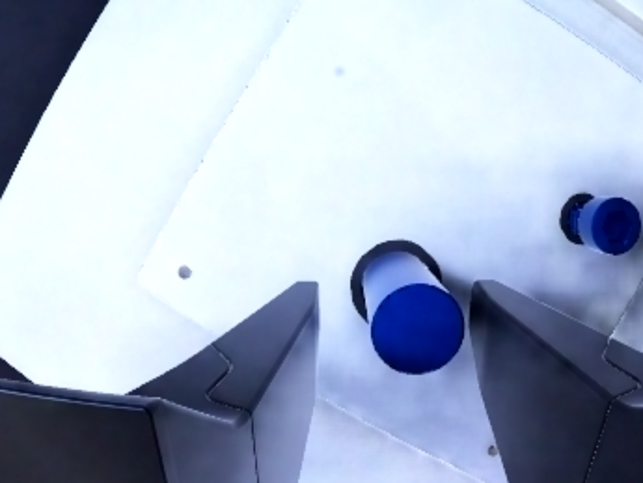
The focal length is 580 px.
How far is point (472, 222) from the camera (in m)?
0.13
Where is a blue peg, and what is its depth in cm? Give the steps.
Pixel: (403, 338)
Endpoints: (369, 319), (458, 304)
Apparent size = √((458 − 369)² + (319 − 304)²) = 90 px
Physical size ≈ 1.5 cm
Depth = focal length × physical size / apparent size = 580 × 1.5 / 90 = 9.7 cm
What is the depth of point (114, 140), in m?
0.15
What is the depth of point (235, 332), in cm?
7.8
